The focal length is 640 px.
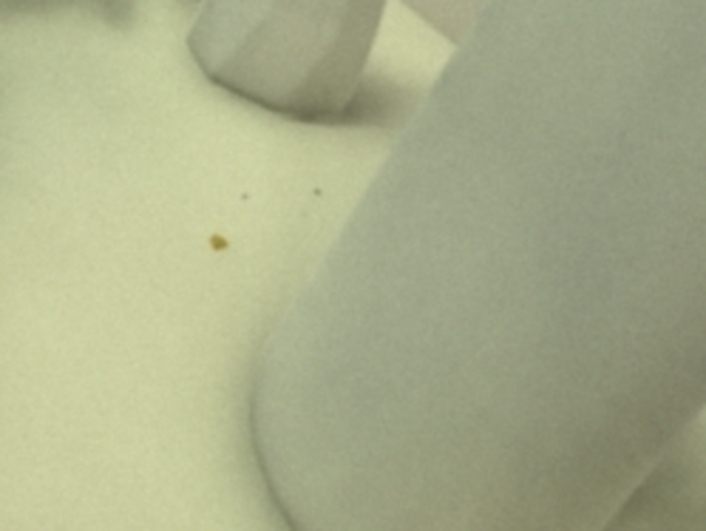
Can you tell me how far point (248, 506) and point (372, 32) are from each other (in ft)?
0.60

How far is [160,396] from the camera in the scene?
0.466ft

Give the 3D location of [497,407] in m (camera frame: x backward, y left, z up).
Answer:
(-0.099, -0.021, -0.020)

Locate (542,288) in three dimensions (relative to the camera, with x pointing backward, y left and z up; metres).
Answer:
(-0.089, -0.026, -0.002)

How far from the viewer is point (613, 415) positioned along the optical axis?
3.84 inches

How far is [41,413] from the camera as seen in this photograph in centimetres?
12.9

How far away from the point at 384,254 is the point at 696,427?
0.15 meters

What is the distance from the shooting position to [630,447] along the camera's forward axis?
10.3 centimetres

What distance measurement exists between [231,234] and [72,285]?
0.05 meters

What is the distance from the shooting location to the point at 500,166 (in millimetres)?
87

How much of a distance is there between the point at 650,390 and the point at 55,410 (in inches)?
4.23

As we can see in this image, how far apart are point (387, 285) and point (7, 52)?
0.582 feet

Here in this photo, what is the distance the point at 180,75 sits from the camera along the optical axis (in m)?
0.24

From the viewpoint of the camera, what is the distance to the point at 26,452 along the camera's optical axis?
0.405 feet

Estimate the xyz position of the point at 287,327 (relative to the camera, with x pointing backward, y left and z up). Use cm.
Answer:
(-13.7, 1.4, -1.2)

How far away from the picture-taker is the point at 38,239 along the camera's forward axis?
0.16m

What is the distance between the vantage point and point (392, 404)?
0.356 ft

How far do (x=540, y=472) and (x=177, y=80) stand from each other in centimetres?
19.2
